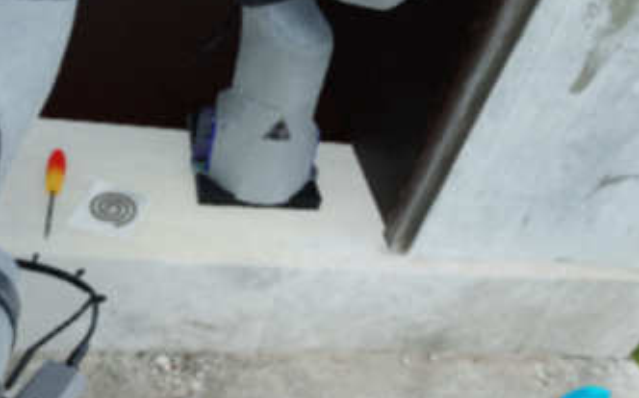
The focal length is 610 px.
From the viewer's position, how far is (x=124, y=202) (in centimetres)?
75.3

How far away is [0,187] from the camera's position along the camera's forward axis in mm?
337

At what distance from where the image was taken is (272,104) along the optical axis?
742mm

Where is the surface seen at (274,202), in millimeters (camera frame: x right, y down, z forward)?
(-64, 5, 825)

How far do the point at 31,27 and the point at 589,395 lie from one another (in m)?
0.91

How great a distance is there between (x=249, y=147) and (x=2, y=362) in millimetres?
437

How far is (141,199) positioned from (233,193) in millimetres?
122

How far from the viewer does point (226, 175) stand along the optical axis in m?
0.81

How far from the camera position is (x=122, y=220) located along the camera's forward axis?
736 mm

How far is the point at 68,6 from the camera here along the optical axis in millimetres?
350

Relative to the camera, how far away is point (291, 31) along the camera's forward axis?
2.293 ft

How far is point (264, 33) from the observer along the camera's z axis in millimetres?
696

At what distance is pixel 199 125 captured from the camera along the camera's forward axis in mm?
909

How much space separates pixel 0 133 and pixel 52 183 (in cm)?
44.6

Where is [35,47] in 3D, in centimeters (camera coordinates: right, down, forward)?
(-16.1, -8.6, 33.3)

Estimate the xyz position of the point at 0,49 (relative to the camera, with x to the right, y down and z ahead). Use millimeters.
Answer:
(-173, -82, 317)
